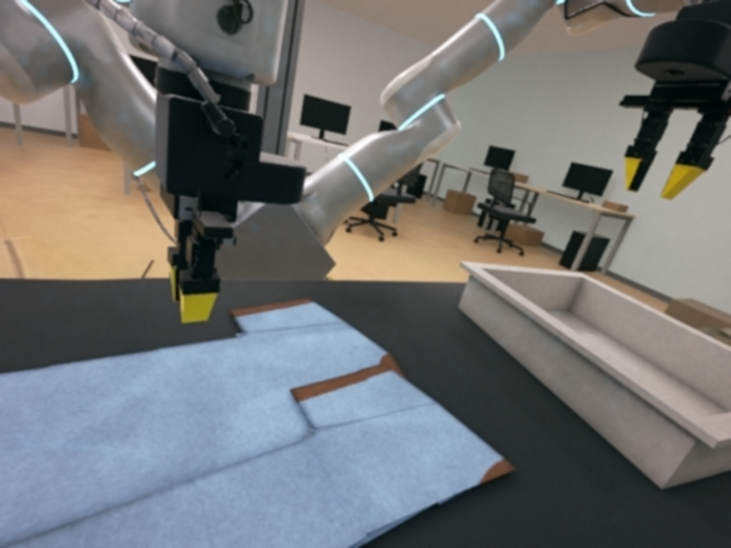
Looking at this photo, is the tub at 636,390 or pixel 502,386 farther from where the picture was taken?
Answer:
pixel 502,386
In this picture, how far from the camera is pixel 70,464?
Answer:
22.5 centimeters
Estimate how far from the lens pixel 358,177 is.
Answer:
78.8 centimeters
For my depth test, please say which of pixel 612,499 and pixel 266,18 is the farther object.
Answer:
pixel 612,499
Depth of pixel 29,421 from the viewer?
Answer:
24.5 centimeters
